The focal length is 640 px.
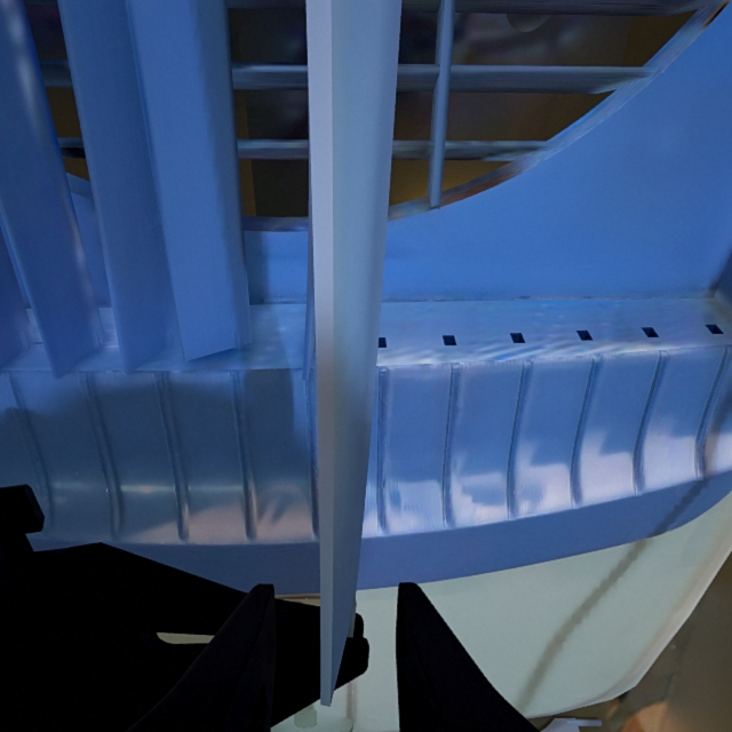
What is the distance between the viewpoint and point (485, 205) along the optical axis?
278mm

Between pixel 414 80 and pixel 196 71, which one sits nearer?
pixel 196 71

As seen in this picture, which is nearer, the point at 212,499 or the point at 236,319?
the point at 236,319

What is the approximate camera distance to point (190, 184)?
0.714 feet

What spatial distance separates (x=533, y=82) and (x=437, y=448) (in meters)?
0.15

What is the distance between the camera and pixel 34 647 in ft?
0.47

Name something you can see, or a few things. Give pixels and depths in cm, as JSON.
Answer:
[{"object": "louver strip", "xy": [357, 212], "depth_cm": 8.2}]

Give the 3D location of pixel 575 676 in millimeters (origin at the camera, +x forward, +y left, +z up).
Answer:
(430, -140, -207)

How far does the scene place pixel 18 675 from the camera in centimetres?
14.1

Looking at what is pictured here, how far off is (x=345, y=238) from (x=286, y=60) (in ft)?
0.99

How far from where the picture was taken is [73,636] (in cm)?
15.9

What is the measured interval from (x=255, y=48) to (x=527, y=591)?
0.33 meters

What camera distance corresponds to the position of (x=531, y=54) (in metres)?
0.50

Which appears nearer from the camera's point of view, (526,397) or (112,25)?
(112,25)

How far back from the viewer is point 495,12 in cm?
24.8

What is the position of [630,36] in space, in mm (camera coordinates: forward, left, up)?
(490, -201, 251)

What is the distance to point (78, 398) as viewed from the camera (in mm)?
260

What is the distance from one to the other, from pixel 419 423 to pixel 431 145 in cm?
11.5
